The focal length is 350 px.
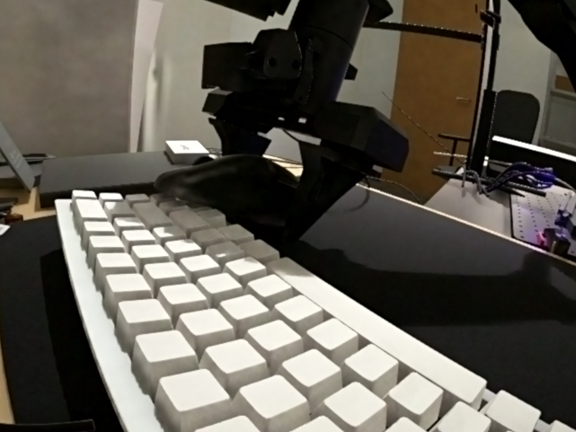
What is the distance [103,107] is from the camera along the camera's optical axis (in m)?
0.53

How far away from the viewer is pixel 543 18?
0.922ft

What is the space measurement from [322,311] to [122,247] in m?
0.09

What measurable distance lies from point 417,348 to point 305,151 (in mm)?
140

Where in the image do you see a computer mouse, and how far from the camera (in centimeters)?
(219, 183), 23.3 centimeters

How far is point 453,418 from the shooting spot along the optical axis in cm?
8.5

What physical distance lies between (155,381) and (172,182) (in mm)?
159

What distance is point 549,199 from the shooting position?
2.000 ft

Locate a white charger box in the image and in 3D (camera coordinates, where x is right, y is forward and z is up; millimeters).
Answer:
(182, 151), at (-131, 423, 80)

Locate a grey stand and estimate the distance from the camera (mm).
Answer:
[13, 166], 269 mm

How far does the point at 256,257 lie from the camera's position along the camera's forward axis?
0.18m

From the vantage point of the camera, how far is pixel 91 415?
0.10 meters

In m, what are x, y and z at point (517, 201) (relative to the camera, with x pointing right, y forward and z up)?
(0.424, 0.561, 0.023)

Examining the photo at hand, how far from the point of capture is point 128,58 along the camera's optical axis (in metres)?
0.53

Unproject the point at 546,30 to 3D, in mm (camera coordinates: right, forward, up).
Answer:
(302, 293, 213)

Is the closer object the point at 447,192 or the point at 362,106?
the point at 362,106

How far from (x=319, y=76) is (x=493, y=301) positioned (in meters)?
0.20

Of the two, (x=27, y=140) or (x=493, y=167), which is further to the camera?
(x=493, y=167)

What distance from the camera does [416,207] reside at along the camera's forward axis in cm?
38.7

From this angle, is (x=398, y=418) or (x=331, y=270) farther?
(x=331, y=270)
